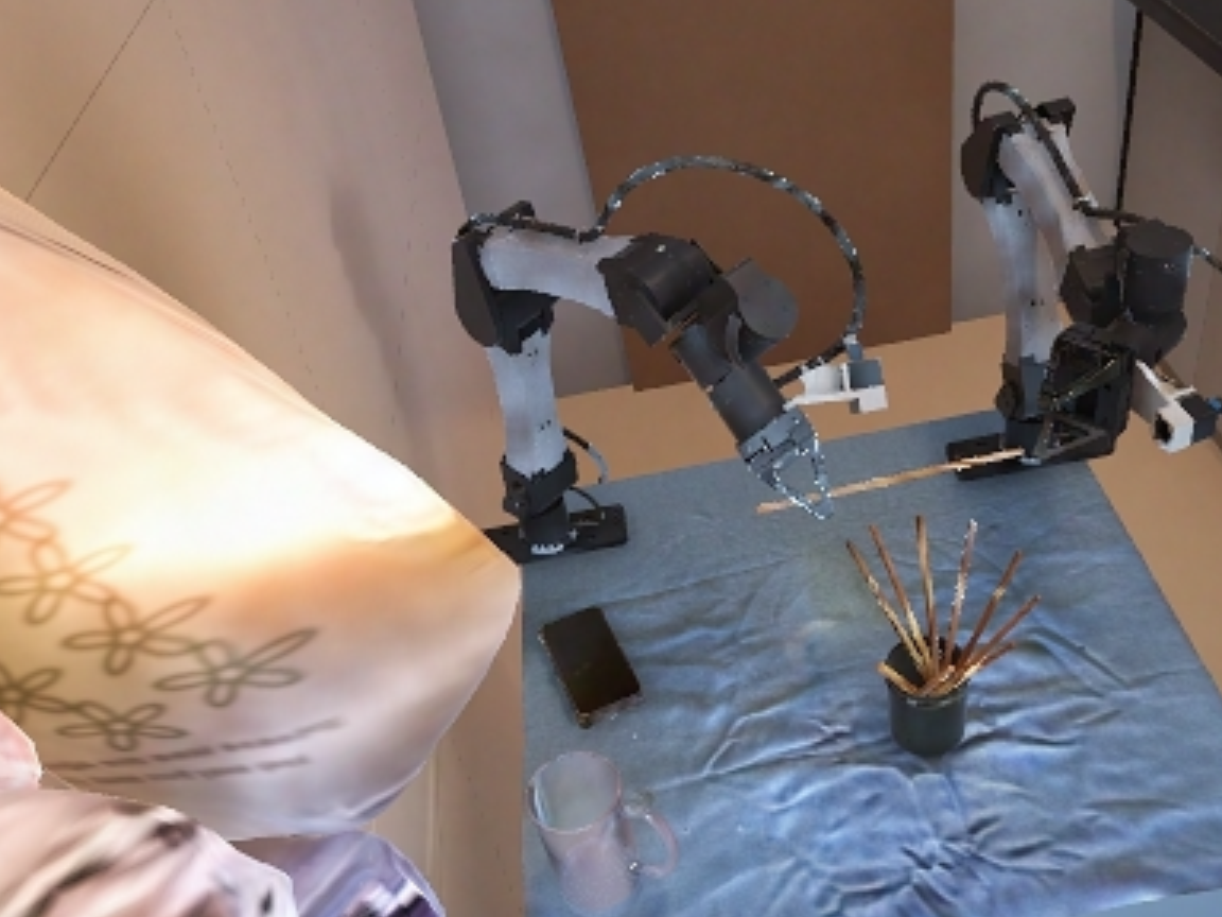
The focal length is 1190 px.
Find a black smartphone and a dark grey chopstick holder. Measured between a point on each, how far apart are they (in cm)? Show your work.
Black smartphone: pixel (606, 670), depth ≈ 133.1 cm
Dark grey chopstick holder: pixel (940, 714), depth ≈ 114.7 cm
Offset across the image ≈ 33.4 cm
Depth offset = 133.1 − 114.7 = 18.4 cm
Distance = √(offset across the image² + depth offset²) = √(33.4² + 18.4²) = 38.1 cm
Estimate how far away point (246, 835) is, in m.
0.65
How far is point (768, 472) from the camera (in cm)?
106.3
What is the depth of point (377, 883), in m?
0.63
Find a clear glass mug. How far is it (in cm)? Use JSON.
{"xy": [574, 803], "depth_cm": 112.6}
